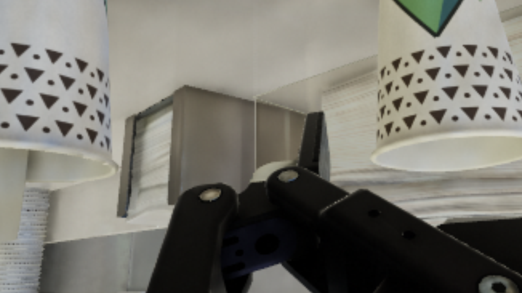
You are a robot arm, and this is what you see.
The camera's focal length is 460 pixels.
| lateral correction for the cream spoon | left |
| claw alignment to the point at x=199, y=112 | left by 0.17 metres / down by 0.11 metres |
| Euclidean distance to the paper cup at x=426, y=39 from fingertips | 0.06 metres |
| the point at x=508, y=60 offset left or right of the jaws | right by 0.04 metres |
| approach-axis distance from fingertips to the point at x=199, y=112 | 0.24 metres |
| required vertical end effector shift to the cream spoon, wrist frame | down by 0.08 metres |
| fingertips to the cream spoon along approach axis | 0.04 metres |
